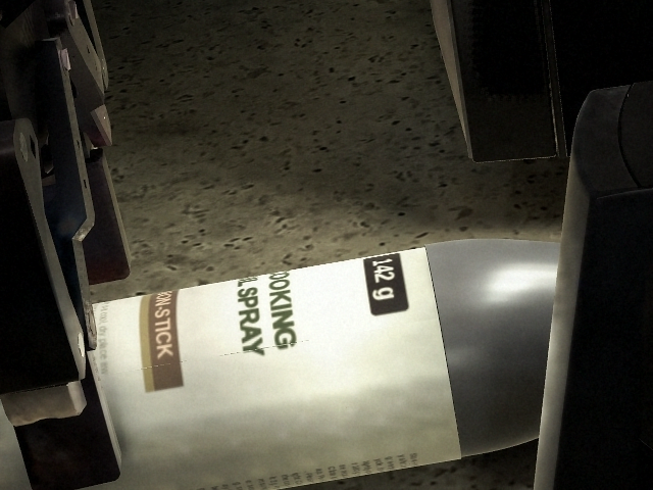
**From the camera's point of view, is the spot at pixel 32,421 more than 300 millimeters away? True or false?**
True

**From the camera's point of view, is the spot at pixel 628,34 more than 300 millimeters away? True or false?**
True

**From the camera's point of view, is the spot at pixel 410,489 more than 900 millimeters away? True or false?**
False

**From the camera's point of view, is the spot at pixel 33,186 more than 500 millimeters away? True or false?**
False

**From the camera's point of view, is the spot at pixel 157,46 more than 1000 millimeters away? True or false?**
False

